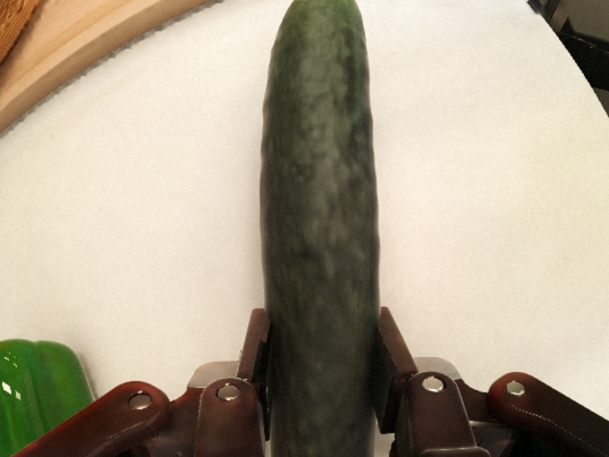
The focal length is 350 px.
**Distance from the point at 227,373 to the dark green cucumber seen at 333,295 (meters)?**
0.035 m.

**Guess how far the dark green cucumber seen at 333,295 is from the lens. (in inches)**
3.6 in.

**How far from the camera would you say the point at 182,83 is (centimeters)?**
18.5 cm.

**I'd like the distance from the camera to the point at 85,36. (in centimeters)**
19.2 cm.

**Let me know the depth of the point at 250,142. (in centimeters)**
16.6 cm.

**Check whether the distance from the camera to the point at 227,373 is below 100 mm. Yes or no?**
Yes.

